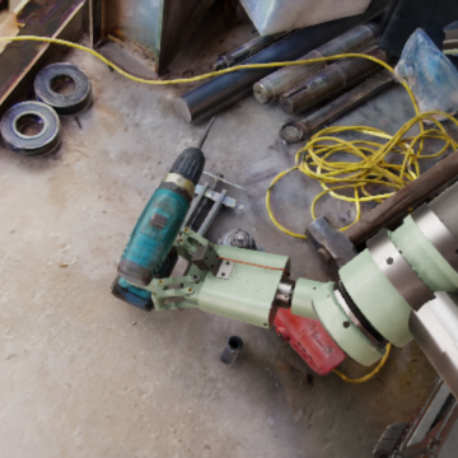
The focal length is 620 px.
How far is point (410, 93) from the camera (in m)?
1.170
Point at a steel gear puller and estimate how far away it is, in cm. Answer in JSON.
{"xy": [219, 201], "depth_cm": 102.5}
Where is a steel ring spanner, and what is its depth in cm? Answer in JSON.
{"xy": [333, 111], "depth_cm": 115.7}
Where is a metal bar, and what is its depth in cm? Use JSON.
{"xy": [270, 90], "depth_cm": 112.2}
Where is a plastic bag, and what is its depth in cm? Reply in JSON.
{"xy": [412, 68], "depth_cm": 115.4}
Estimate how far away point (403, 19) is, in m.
1.269
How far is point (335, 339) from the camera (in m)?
0.430
